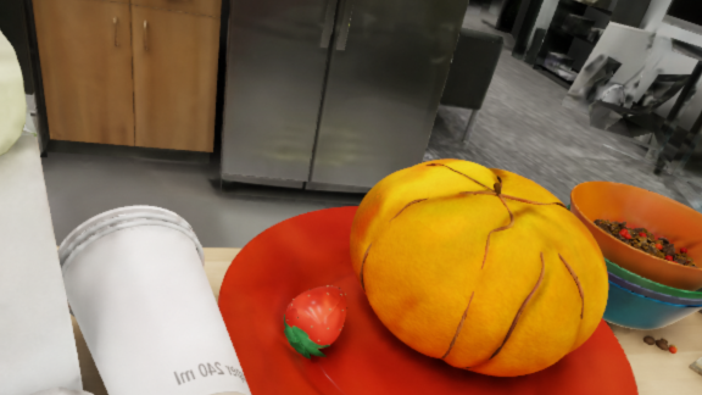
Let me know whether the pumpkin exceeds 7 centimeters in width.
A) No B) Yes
B
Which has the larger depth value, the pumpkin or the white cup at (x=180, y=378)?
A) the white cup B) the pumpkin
B
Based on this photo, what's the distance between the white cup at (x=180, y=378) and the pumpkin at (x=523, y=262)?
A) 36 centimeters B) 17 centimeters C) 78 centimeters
B
